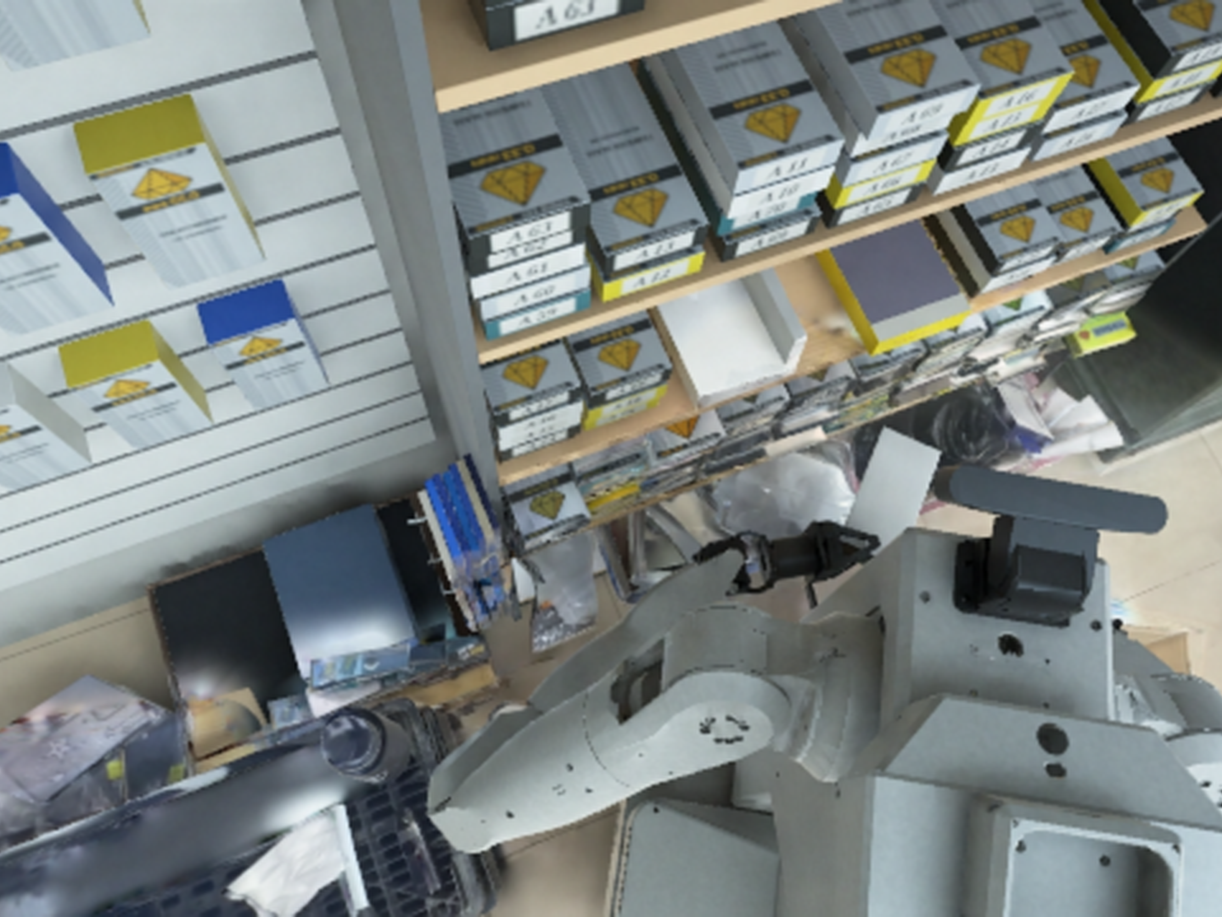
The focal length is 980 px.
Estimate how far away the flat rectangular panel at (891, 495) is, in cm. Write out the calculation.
Real size ~ 9.0 cm
Edges: (860, 483), (921, 507)
Size in pixels = sqrt((921 - 860)**2 + (507 - 483)**2) = 66 px
Distance = focal length * real size / size in pixels = 980 * 9.0 / 66 = 133.6 cm
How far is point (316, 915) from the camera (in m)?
1.38
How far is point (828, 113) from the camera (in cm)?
80.6
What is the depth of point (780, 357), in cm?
118.6
